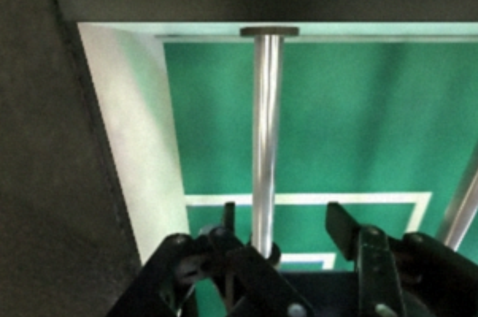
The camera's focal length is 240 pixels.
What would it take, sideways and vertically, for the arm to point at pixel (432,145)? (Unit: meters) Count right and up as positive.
[0.162, 0.034]
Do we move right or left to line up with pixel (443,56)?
right
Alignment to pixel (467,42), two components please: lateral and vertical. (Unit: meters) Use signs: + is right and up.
[0.159, 0.122]
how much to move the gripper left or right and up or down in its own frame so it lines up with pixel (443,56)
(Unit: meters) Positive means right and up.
[0.144, 0.112]
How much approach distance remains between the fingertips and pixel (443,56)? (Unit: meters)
0.057
